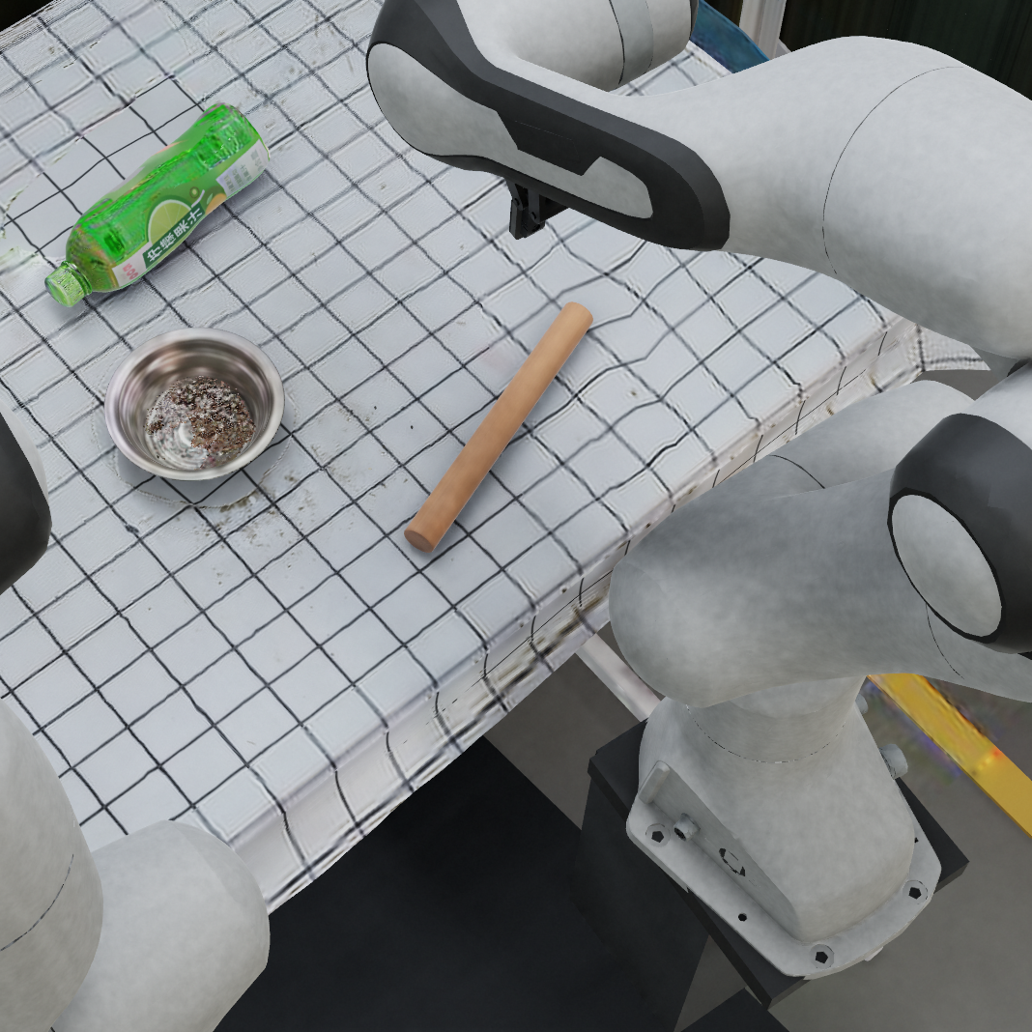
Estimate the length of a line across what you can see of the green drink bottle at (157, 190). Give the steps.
True span ≈ 6.6 cm
Edges: (138, 167), (191, 231)
Span in pixels = sqrt((191 - 138)^2 + (231 - 167)^2) = 83 px
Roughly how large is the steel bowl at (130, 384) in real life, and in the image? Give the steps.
True span ≈ 13.5 cm
Edges: (104, 404), (285, 404)
Span in pixels = 285 - 104 = 181 px
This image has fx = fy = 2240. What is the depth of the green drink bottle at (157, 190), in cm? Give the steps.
Depth = focal length * true span / span in pixels = 2240 * 6.6 / 83 = 178.1 cm
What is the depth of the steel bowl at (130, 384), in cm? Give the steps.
Depth = focal length * true span / span in pixels = 2240 * 13.5 / 181 = 167.1 cm
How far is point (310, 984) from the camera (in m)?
2.00
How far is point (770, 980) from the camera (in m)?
1.47
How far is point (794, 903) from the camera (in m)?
1.45
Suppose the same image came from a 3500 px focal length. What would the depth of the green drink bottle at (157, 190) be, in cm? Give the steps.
Depth = focal length * true span / span in pixels = 3500 * 6.6 / 83 = 278.3 cm
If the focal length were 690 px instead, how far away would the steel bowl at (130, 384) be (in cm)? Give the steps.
Depth = focal length * true span / span in pixels = 690 * 13.5 / 181 = 51.5 cm
